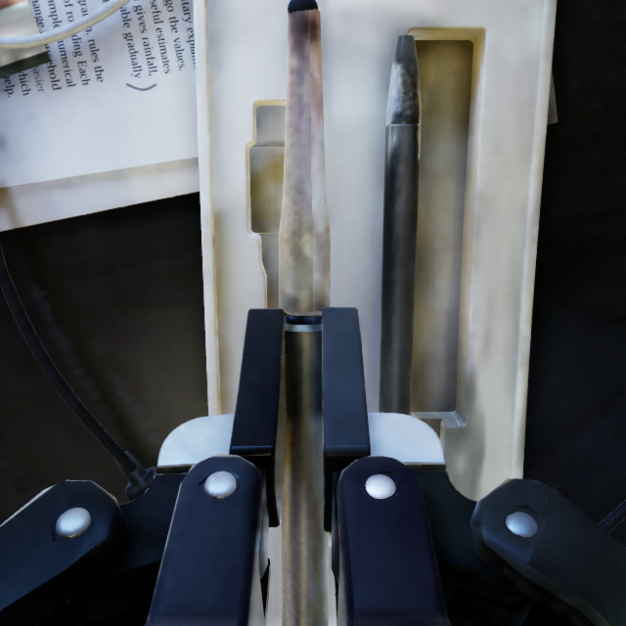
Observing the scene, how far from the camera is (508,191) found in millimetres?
168

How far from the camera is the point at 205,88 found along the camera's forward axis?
158 millimetres

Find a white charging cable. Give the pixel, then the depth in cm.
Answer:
[66, 31], 16.7 cm

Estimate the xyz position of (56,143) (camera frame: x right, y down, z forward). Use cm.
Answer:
(-7.4, -4.9, 17.6)

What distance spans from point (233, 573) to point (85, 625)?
28 mm

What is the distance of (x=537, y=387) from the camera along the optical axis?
0.644 ft

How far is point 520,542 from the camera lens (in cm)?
7.8

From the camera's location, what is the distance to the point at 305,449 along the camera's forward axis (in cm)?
12.6

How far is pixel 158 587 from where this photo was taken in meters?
0.07

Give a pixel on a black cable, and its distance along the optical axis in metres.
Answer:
(137, 485), 0.191 metres

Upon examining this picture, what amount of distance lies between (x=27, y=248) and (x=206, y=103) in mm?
73

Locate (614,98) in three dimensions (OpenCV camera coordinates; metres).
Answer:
(0.089, -0.063, 0.181)

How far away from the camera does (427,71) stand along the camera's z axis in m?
0.17

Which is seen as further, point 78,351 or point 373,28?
point 78,351

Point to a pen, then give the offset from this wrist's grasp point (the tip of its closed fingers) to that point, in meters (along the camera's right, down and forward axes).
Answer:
(392, 335), offset (0.023, -0.001, 0.038)

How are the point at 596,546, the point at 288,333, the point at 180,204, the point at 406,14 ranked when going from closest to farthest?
the point at 596,546, the point at 288,333, the point at 406,14, the point at 180,204

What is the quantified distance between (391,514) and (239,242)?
10.4 cm

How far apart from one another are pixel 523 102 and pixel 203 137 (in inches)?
3.35

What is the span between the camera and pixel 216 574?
75 mm

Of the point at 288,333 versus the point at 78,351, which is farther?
the point at 78,351
